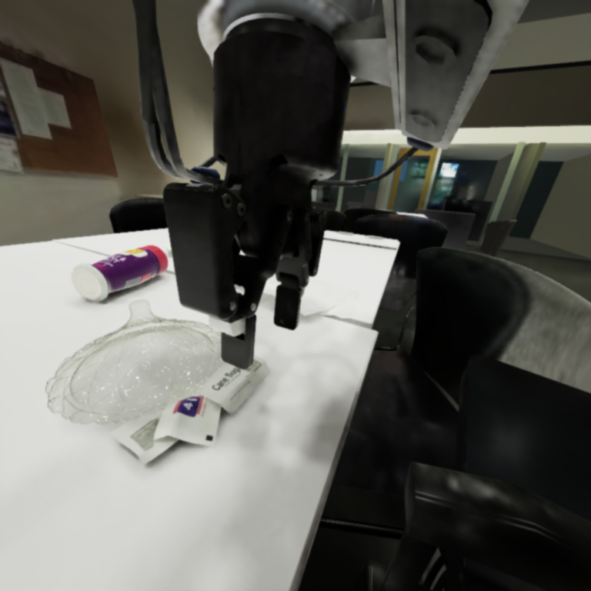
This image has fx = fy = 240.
| the white crumpled sheet @ (333, 296) observed depth (cm) | 37.1 |
| distance from the white sugar packet @ (204, 417) to the white crumpled sheet @ (333, 296) (cm) | 25.5 |
| the white sugar packet @ (204, 417) depth estimate (cm) | 15.8 |
| lens-to-paper sugar sachet @ (235, 385) distance (cm) | 17.9 |
| true distance the paper sugar sachet @ (235, 385) to the clear glassware @ (141, 377) (cm) | 6.4 |
